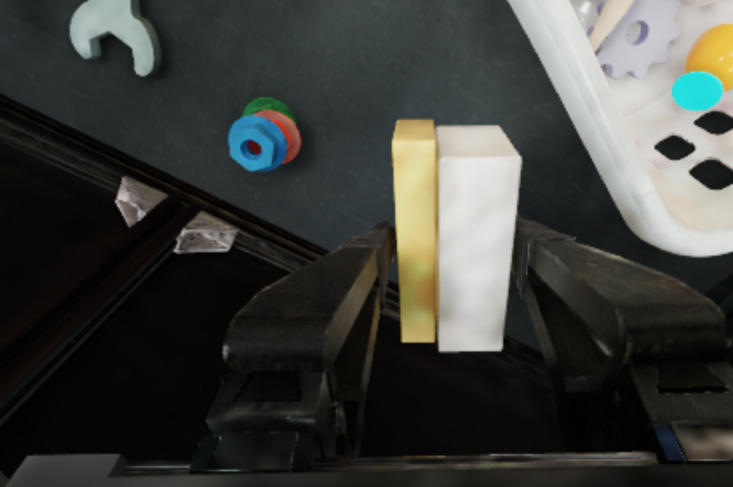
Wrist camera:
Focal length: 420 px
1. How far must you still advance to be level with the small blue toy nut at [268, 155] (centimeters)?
10.1 cm
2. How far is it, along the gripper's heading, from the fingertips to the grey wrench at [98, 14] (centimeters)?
13.9 cm
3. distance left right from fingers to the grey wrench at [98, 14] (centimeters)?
19.0 cm to the left
